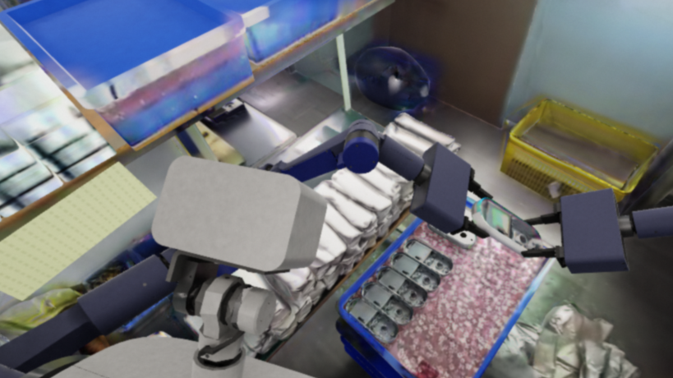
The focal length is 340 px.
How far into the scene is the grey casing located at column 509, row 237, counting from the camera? ~62.0 centimeters
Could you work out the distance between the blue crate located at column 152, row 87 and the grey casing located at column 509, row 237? ~67.1 centimeters
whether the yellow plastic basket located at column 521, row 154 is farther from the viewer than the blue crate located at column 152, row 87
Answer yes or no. yes
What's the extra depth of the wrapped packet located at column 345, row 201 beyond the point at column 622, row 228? ~39.6 centimeters
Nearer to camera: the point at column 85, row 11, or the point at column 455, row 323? the point at column 85, row 11
